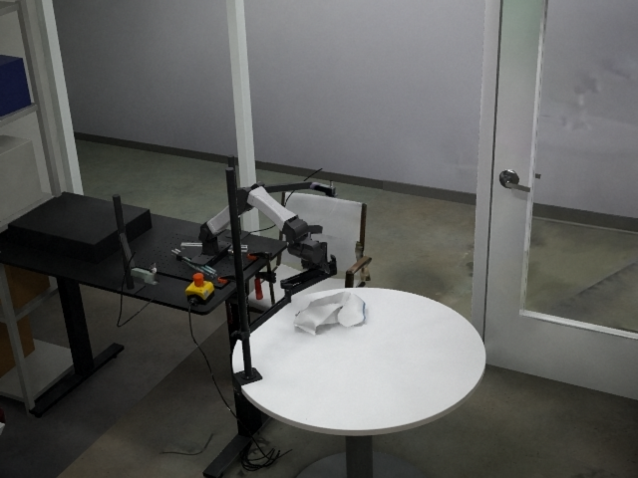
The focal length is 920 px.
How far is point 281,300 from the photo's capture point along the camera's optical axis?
3.248 m

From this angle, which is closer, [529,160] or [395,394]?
[395,394]

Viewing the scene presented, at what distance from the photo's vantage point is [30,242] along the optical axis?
378.6 centimetres

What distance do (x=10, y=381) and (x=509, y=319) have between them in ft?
7.621

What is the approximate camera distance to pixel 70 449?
12.901 feet

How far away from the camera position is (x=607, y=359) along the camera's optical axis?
4095mm

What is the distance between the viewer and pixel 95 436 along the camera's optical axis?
4.005 metres

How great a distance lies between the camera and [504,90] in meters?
3.783

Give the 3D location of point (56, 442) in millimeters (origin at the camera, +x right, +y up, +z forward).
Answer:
(-1137, -882, 3977)

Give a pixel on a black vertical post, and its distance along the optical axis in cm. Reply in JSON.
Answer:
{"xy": [244, 328], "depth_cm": 305.9}

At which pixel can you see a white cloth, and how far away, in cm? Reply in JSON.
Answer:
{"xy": [321, 310], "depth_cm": 339.3}

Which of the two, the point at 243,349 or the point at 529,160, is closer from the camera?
the point at 243,349

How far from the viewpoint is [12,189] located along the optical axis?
384.4 centimetres

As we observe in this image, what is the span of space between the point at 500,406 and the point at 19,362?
6.982ft

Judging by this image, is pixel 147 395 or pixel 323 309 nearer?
pixel 323 309

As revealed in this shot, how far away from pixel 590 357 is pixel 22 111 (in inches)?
105.55

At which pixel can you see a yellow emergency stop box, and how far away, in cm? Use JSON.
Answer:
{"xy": [193, 292], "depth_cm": 331.2}

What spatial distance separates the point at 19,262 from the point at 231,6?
1.497 metres

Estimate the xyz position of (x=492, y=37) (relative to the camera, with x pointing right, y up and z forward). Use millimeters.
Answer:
(702, 815, 3711)

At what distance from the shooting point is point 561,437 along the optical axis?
3.897 m
